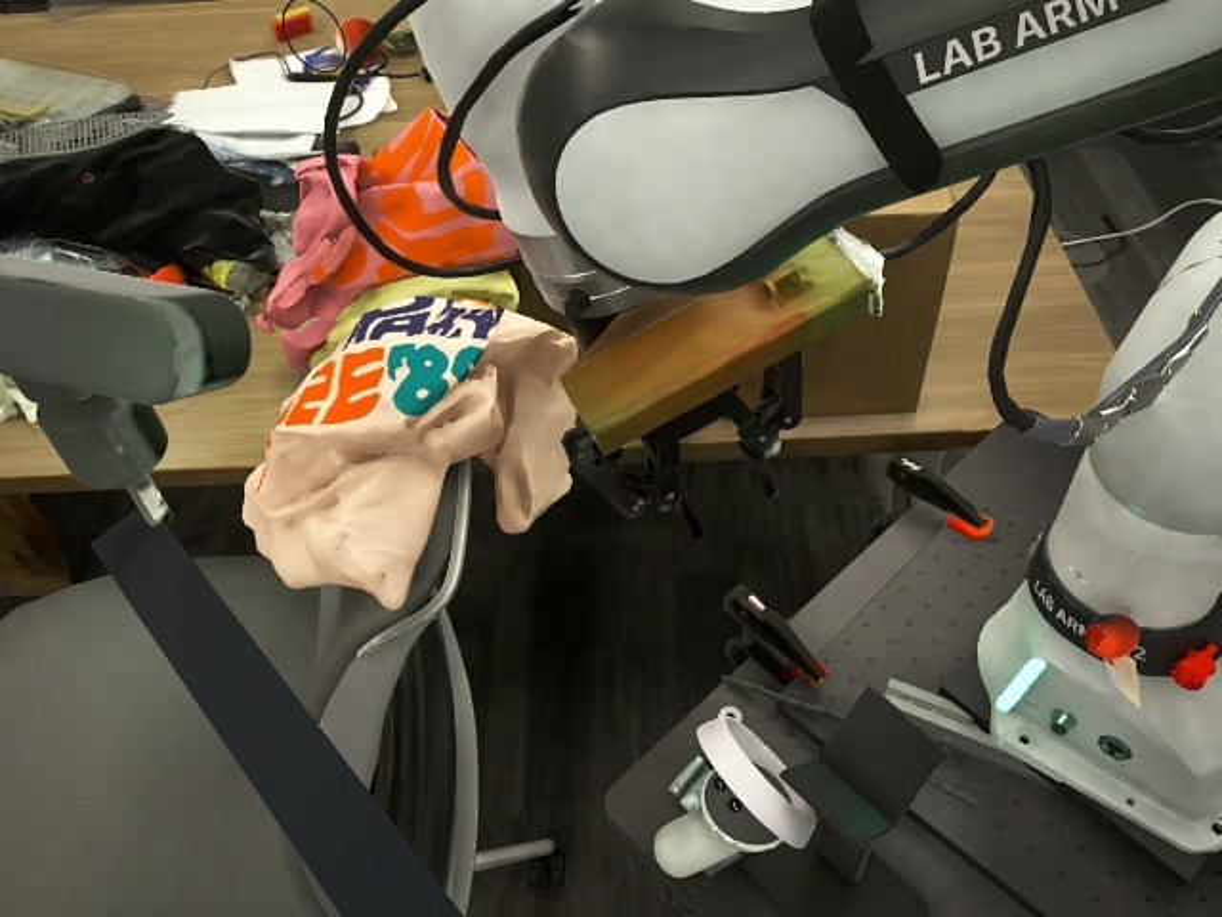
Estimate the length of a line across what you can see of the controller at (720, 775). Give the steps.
Real span ≈ 8.7 cm
Edges: (707, 722), (739, 849)
Span in the image = √((739 − 707)² + (849 − 722)²) = 131 px
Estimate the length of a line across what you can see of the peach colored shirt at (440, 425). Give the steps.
Real span ≈ 23.3 cm
Edges: (279, 573), (549, 326)
Span in the image = √((549 − 279)² + (573 − 326)²) = 366 px
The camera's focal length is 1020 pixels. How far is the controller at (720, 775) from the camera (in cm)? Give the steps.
Distance from the camera = focal length × real span / span in the image = 1020 × 8.7 / 131 = 67.7 cm
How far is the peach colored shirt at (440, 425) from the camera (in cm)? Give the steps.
Distance from the camera = focal length × real span / span in the image = 1020 × 23.3 / 366 = 64.9 cm
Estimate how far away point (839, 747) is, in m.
0.668
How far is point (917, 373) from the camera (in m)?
1.073
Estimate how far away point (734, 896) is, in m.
0.738
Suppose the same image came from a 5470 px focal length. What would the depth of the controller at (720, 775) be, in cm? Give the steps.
Distance from the camera = focal length × real span / span in the image = 5470 × 8.7 / 131 = 363.3 cm
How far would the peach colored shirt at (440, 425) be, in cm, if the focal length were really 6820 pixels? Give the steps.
Distance from the camera = focal length × real span / span in the image = 6820 × 23.3 / 366 = 434.2 cm
